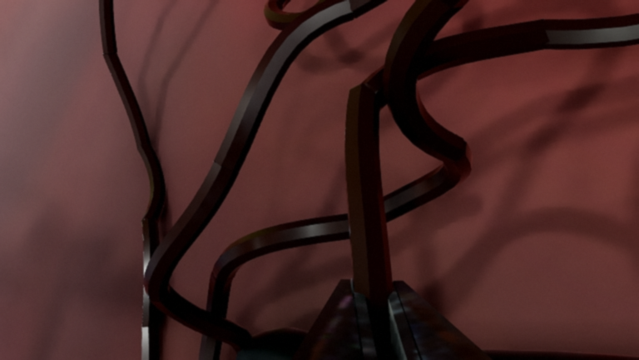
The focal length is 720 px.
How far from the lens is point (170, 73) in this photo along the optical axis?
0.791 ft

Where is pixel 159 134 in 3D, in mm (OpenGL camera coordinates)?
(-52, 15, -232)

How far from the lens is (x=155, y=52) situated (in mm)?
255

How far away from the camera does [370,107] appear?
9.4 centimetres

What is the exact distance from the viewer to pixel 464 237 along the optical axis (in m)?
0.136

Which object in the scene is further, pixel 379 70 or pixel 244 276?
pixel 244 276

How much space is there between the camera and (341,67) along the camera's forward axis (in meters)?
0.179

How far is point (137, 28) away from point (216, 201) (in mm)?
174

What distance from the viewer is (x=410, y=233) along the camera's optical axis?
0.145 metres

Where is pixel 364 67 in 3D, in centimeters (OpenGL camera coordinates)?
(1.1, 2.7, -17.3)

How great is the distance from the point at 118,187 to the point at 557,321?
0.162 meters

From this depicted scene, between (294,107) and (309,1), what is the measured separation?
0.033 metres

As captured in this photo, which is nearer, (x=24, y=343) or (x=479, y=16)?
(x=479, y=16)

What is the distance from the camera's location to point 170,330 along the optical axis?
19.1 centimetres

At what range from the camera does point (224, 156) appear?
0.378 feet

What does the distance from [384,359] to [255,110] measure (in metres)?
0.053

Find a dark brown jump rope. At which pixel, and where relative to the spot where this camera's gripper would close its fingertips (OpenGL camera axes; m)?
(375, 276), offset (0.000, 0.003, 0.011)

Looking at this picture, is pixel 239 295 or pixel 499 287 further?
pixel 239 295
